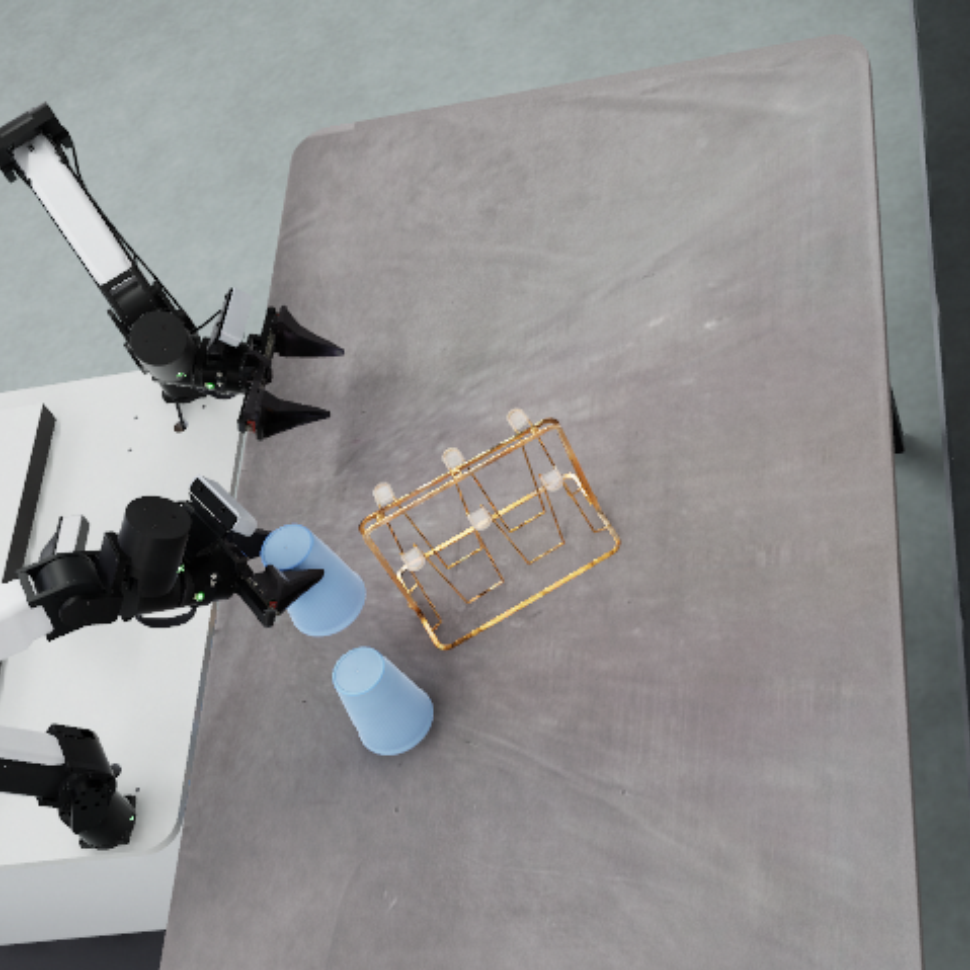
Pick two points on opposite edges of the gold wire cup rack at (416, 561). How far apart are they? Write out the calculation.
True size ~ 18.9 cm
Edges: (444, 451), (532, 602)
Size in the image = sqrt((532 - 444)**2 + (602 - 451)**2) = 175 px
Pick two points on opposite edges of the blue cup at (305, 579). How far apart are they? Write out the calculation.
True size ~ 12.6 cm
Edges: (265, 539), (350, 624)
Size in the image = sqrt((350 - 265)**2 + (624 - 539)**2) = 120 px
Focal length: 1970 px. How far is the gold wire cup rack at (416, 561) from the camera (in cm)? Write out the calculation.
Depth = focal length * true size / size in the image = 1970 * 18.9 / 175 = 212.8 cm
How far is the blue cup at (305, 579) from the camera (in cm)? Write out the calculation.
Depth = focal length * true size / size in the image = 1970 * 12.6 / 120 = 206.8 cm
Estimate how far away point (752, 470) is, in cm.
213.9
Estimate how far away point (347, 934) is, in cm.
195.8
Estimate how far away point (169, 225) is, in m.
3.73
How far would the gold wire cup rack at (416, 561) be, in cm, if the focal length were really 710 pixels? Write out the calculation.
Depth = focal length * true size / size in the image = 710 * 18.9 / 175 = 76.7 cm
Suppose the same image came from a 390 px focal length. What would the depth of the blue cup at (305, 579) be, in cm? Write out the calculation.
Depth = focal length * true size / size in the image = 390 * 12.6 / 120 = 41.0 cm
